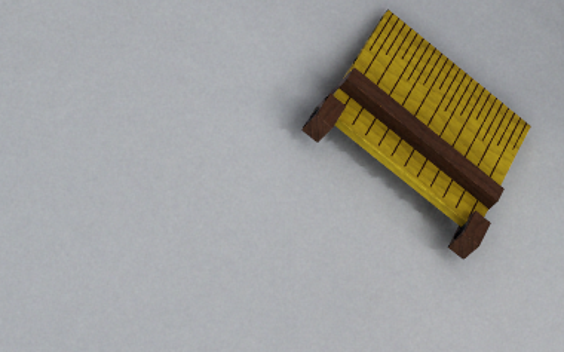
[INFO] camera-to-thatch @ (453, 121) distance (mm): 1055
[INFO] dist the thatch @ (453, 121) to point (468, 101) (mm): 18
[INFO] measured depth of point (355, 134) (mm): 1017
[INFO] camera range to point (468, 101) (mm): 1068
